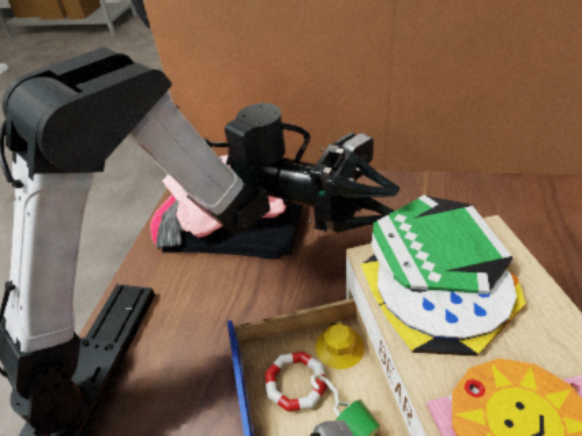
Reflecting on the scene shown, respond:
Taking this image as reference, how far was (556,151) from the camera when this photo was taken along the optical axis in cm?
81.1

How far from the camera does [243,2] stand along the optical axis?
720 millimetres

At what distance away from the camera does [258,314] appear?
676mm

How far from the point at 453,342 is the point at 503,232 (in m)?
0.18

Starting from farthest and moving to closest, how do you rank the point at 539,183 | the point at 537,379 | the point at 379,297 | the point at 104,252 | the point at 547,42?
the point at 104,252, the point at 539,183, the point at 547,42, the point at 379,297, the point at 537,379

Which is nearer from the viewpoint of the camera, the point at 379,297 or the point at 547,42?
the point at 379,297

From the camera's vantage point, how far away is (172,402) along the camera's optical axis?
1.926ft

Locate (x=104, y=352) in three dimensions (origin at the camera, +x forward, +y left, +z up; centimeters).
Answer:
(61.6, 25.0, -18.0)

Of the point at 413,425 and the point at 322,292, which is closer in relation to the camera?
the point at 413,425

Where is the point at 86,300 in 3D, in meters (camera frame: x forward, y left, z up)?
(1.677, 0.747, -0.301)

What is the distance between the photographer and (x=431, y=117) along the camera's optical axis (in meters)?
0.80

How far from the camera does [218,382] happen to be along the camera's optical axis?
1.978 feet

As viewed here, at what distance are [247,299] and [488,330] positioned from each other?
1.150 ft

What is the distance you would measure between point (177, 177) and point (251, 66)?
14.04 inches

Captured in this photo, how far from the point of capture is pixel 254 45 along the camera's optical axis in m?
0.77

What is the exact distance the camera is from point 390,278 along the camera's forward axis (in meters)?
0.52

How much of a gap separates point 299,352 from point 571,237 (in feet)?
1.52
